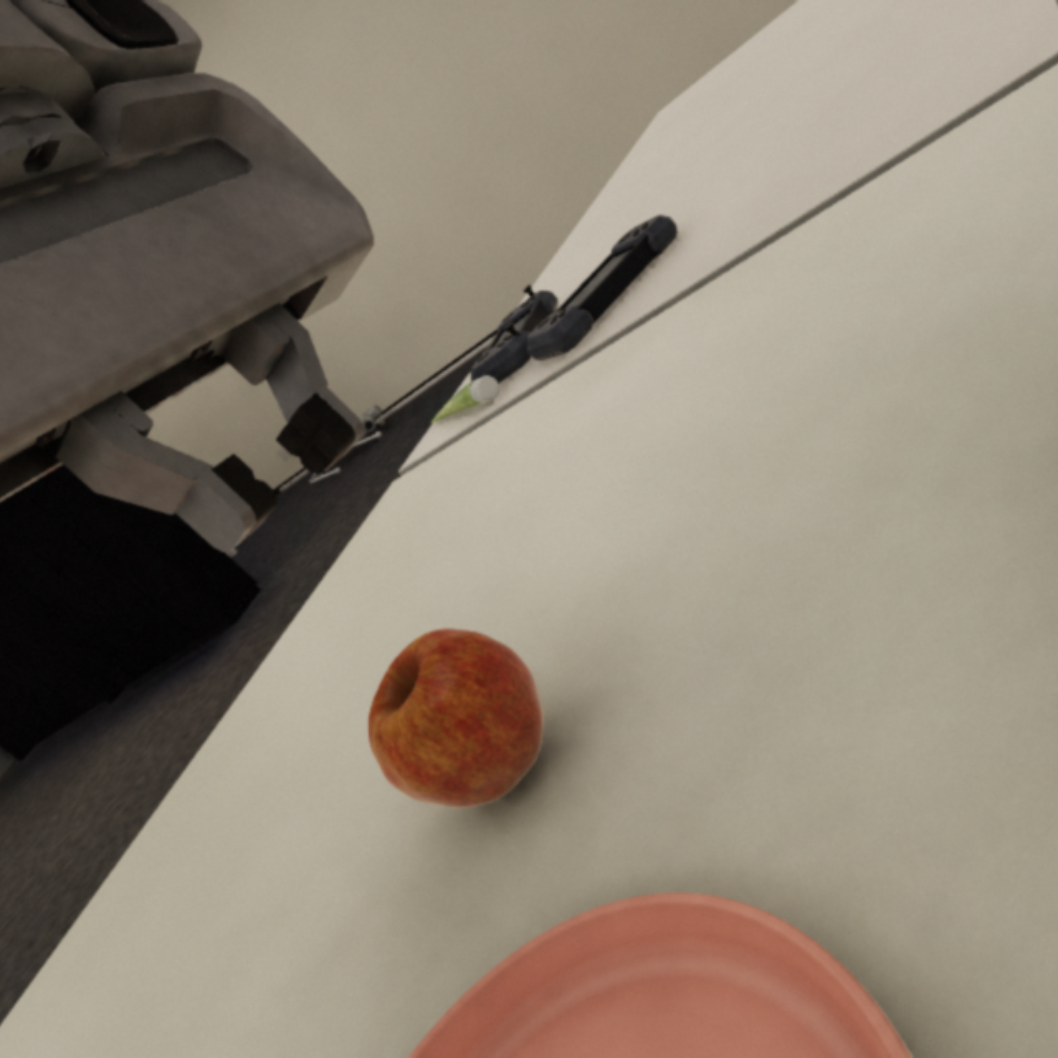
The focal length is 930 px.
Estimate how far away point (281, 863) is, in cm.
51.4
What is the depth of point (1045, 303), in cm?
41.0
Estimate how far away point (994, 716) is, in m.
0.267
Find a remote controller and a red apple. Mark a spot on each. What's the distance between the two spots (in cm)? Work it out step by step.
Remote controller: at (594, 298), depth ≈ 95.1 cm
Red apple: at (443, 683), depth ≈ 37.8 cm
Gap across the image ≈ 31.0 cm
Depth gap = 95.1 - 37.8 = 57.3 cm
Straight-line distance = sqrt(gap across the image^2 + depth gap^2) = sqrt(31.0^2 + 57.3^2) = 65.1 cm
